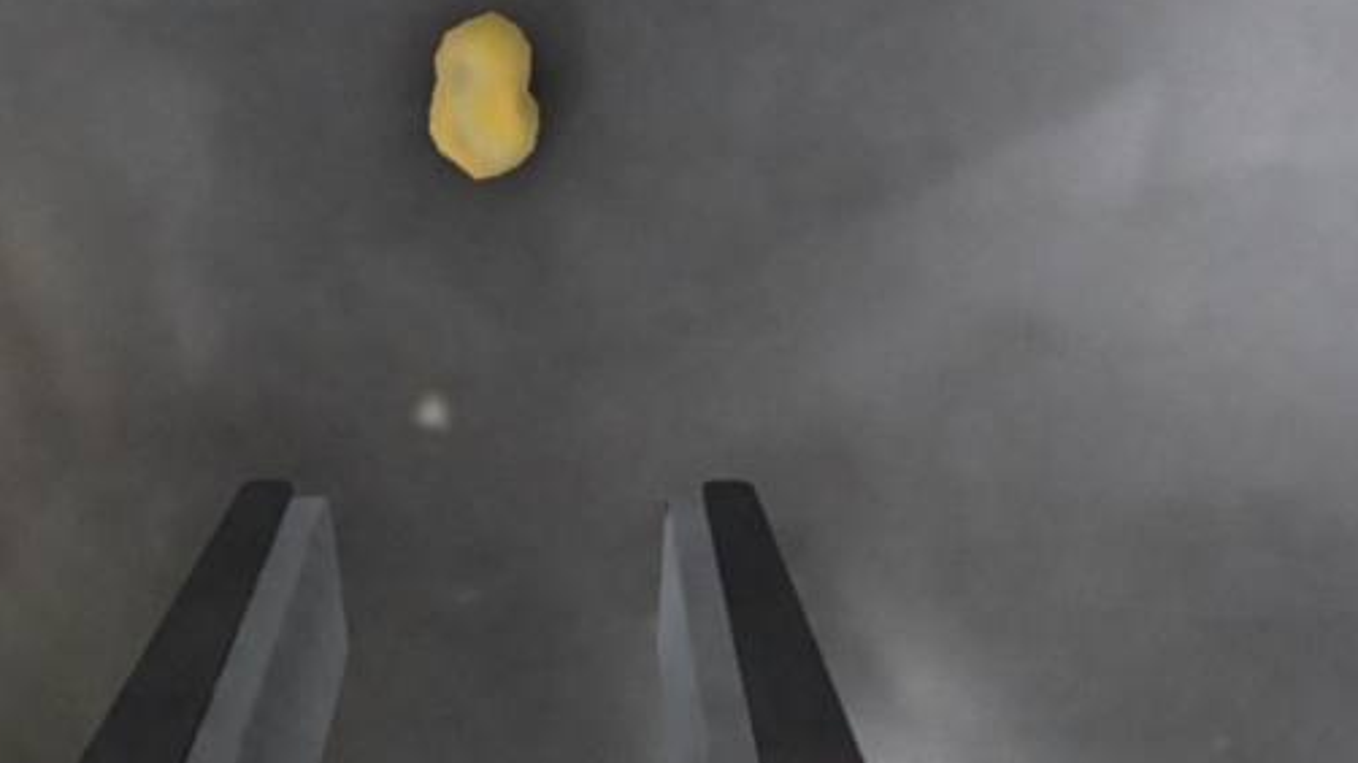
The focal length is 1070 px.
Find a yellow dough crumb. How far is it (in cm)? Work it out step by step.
Position in the image: (496, 66)
Edge pixels: (484, 14), (484, 175)
Apparent size = 175 − 14 = 161 px
Actual size ≈ 1.5 cm
Distance from the camera = focal length × actual size / apparent size = 1070 × 1.5 / 161 = 10.0 cm
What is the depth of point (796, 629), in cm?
7.5
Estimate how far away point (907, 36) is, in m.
0.11
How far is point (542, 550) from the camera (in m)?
0.14
